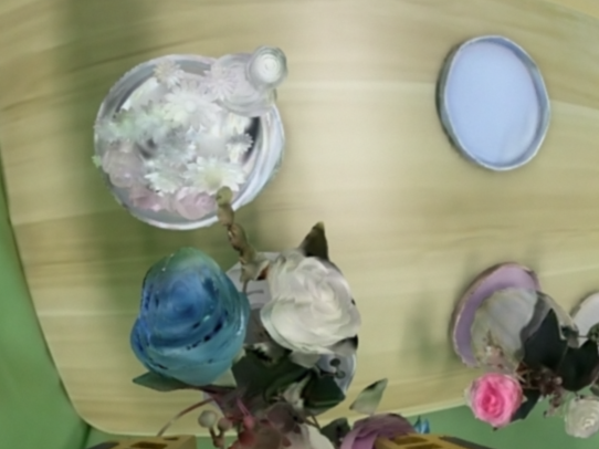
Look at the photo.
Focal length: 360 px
**Let me know the depth of the white pot at [147, 141].**
14.7 cm

**How wide do my fingers need to spread to hold the blue rose at [205, 335]?**
3.5 cm

**Which sits further from the lens, the white marbled pot at [295, 344] or the blue rose at [205, 335]?**
The white marbled pot

**Say the depth of the light blue saucer at [511, 124].**
24.4 cm

